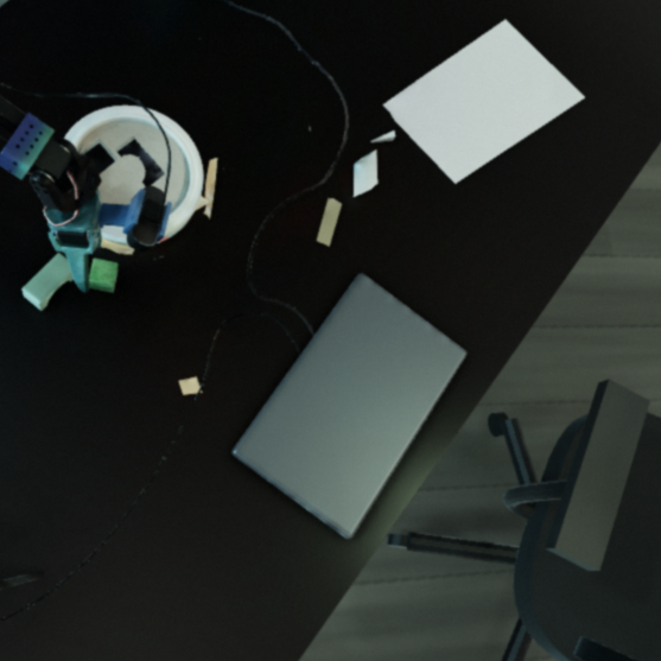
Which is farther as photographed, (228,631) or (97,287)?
(97,287)

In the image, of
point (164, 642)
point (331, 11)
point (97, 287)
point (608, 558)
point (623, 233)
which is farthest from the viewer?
point (623, 233)

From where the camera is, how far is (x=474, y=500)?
5.844ft

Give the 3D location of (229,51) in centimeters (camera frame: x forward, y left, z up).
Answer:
(106.5, 13.8, 37.7)

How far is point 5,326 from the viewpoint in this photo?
2.888ft

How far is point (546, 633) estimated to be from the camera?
4.055 ft

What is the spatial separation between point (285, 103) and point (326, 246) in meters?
0.209

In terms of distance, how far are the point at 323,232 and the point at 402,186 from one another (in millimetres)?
138

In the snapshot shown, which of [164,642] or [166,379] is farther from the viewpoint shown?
[166,379]

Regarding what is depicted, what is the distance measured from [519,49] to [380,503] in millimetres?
714

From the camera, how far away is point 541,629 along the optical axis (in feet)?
4.058

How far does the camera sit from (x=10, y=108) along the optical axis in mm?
720

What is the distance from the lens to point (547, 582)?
4.136 feet

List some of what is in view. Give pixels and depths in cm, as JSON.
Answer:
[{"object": "paper sheet", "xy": [464, 114], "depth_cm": 114.1}, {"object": "laptop", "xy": [360, 366], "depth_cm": 97.3}]

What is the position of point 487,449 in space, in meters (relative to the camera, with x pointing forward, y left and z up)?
(1.826, -0.361, -0.277)

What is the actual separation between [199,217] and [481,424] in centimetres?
106.1

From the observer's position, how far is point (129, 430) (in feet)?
2.913

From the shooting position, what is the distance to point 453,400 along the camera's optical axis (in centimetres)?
101.5
